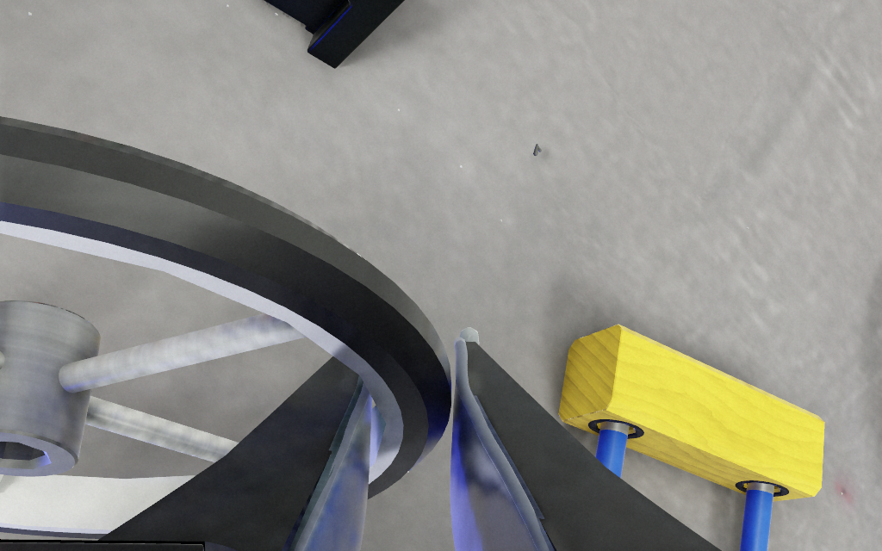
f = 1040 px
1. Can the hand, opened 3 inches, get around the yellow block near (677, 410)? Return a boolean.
True
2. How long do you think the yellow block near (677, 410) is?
3.4 inches
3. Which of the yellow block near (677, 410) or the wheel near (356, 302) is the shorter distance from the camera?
The wheel
